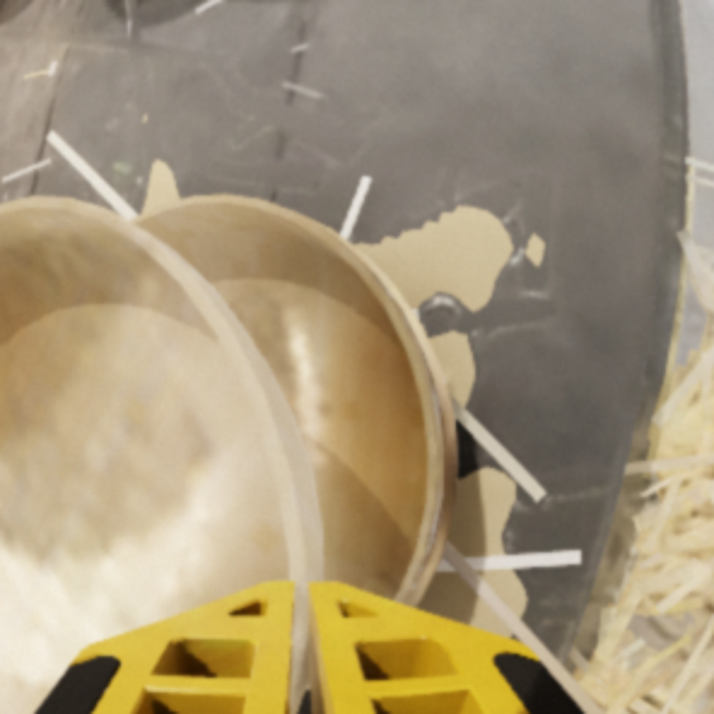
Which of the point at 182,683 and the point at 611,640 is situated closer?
the point at 182,683

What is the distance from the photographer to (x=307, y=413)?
0.18 m

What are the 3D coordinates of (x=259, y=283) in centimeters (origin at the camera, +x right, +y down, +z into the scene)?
(-3.1, -2.4, 18.8)

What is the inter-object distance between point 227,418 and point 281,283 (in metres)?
0.07

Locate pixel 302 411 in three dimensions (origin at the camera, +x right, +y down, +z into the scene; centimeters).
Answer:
(-1.7, 1.7, 18.0)

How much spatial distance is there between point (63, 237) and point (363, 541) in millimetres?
119

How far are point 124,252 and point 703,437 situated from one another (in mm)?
222

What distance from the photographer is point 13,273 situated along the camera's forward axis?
0.14 meters

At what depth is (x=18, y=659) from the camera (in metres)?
0.14

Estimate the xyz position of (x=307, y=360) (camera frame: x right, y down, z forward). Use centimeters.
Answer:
(-1.5, 0.1, 18.0)

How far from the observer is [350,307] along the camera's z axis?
0.574 ft

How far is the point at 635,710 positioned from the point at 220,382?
0.759 feet

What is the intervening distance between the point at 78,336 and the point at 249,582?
0.252 feet

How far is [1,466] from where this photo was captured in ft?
0.48

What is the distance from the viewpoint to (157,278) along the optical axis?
130 millimetres

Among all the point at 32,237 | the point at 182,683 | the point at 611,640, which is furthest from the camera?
the point at 611,640

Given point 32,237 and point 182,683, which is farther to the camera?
point 32,237

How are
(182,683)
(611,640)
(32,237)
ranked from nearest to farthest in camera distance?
1. (182,683)
2. (32,237)
3. (611,640)

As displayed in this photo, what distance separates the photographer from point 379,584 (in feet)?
0.54

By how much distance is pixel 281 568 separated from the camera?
11.7 centimetres

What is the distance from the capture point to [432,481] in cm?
13.3

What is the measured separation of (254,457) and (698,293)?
20.4 cm
